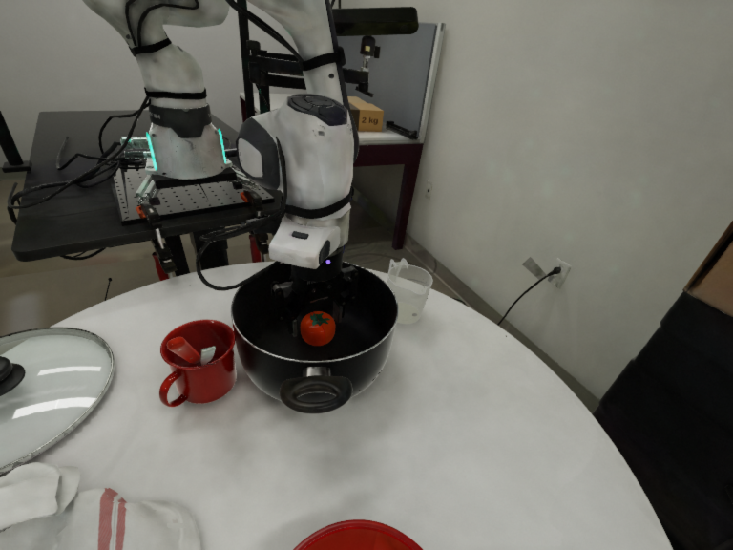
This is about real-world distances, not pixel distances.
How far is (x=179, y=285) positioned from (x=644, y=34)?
1431mm

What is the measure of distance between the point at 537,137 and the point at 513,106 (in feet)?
0.618

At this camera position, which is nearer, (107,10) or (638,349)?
(107,10)

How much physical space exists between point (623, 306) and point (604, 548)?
3.508 ft

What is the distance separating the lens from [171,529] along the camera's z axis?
0.347 m

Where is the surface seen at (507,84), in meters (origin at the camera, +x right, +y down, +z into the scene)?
(0.592, -0.801, 1.498)

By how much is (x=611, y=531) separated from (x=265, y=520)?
1.272 ft

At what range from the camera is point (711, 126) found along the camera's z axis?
0.951 meters

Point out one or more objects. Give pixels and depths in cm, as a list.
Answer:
- red handled utensil (194, 358): 43.0 cm
- clear measuring cup (406, 285): 70.0 cm

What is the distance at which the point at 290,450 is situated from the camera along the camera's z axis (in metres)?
0.448

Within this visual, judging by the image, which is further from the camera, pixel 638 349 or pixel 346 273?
pixel 638 349

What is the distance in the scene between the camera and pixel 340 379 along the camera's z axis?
413mm

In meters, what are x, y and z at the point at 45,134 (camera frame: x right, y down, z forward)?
(-1.014, -0.445, 1.125)

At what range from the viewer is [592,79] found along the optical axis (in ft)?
3.927

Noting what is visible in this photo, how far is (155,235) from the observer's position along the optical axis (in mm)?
681

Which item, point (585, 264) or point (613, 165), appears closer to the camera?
point (613, 165)

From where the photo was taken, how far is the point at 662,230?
1.091 m

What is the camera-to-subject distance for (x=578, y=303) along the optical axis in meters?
1.380
